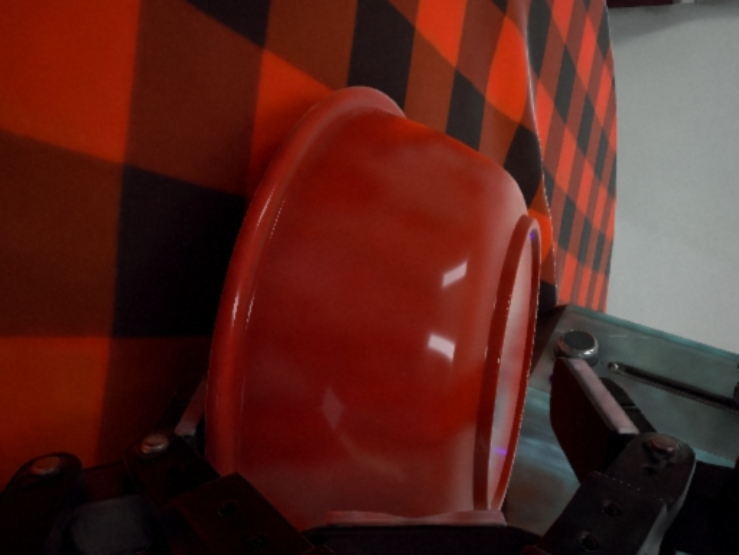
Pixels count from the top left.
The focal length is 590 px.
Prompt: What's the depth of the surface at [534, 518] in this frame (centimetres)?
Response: 37.7

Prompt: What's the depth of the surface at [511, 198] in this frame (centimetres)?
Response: 16.1

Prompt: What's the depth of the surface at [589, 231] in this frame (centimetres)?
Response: 56.8

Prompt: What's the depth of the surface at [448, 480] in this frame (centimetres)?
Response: 13.5

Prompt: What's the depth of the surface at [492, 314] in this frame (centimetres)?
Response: 14.0

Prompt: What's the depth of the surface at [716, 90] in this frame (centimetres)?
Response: 92.9

